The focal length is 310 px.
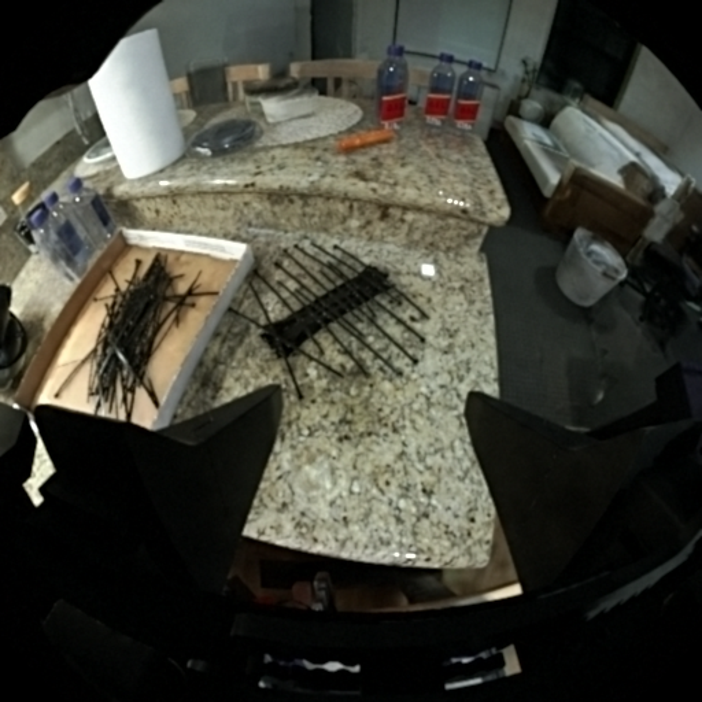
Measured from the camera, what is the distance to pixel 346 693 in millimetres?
223

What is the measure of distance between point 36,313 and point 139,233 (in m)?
0.321

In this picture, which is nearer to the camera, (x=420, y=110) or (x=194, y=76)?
(x=420, y=110)

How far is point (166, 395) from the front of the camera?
326mm

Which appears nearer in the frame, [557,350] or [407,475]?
[407,475]

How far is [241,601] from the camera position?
3.4 centimetres

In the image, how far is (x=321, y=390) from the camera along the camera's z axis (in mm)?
381

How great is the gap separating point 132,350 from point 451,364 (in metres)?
0.464

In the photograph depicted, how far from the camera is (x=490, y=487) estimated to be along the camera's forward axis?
0.084m

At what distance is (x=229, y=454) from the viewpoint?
2.66 inches

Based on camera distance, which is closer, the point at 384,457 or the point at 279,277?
the point at 384,457

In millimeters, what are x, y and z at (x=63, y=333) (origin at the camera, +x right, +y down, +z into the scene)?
(-526, -31, 397)

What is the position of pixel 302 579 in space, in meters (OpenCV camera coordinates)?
(-0.168, 0.786, 0.861)

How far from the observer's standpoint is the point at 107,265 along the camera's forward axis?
0.470 metres

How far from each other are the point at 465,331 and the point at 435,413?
13.7 centimetres

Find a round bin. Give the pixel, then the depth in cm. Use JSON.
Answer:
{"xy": [597, 268], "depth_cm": 130.9}

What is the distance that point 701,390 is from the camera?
19.39 inches

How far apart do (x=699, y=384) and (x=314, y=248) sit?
1146 mm

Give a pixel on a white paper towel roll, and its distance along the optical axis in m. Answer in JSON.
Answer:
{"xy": [158, 135], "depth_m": 0.397}
